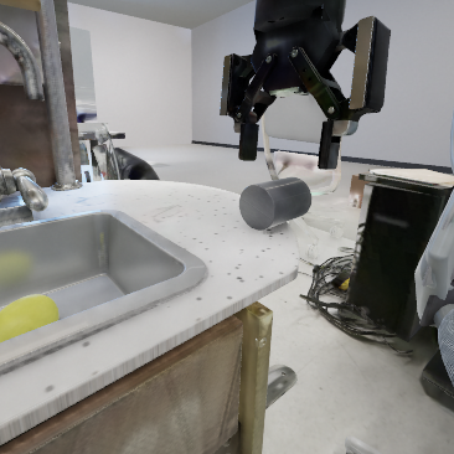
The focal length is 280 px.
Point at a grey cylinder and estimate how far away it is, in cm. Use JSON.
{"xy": [277, 206], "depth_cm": 24.9}
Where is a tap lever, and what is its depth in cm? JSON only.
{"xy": [35, 195], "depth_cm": 26.2}
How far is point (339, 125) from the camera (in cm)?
21.4
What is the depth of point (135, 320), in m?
0.14
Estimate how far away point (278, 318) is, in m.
0.99
